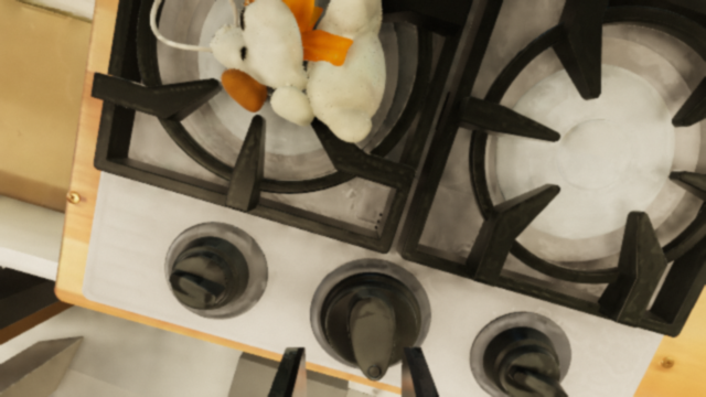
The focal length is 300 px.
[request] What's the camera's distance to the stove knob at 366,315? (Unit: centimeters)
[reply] 13.3cm
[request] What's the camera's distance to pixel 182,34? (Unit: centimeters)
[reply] 13.4cm
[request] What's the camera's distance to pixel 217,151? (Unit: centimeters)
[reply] 14.2cm
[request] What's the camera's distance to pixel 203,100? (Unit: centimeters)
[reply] 12.3cm
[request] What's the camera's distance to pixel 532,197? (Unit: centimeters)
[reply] 12.4cm
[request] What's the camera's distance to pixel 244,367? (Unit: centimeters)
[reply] 76.7cm
